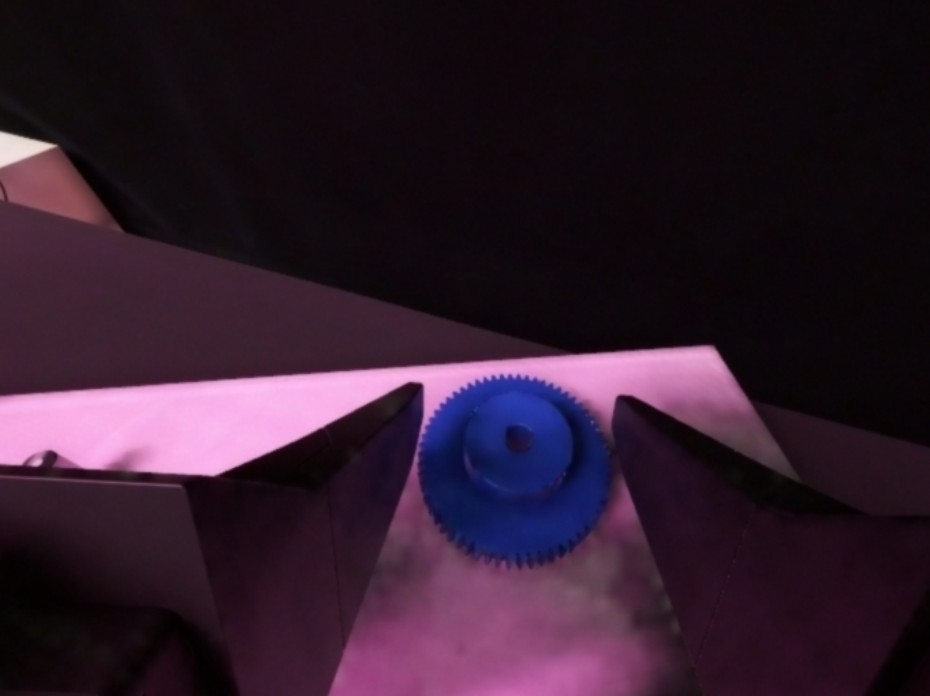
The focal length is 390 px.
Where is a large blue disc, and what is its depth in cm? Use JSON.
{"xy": [541, 494], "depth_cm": 11.2}
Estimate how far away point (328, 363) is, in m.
0.16
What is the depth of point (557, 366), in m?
0.16
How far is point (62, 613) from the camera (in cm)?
3.7
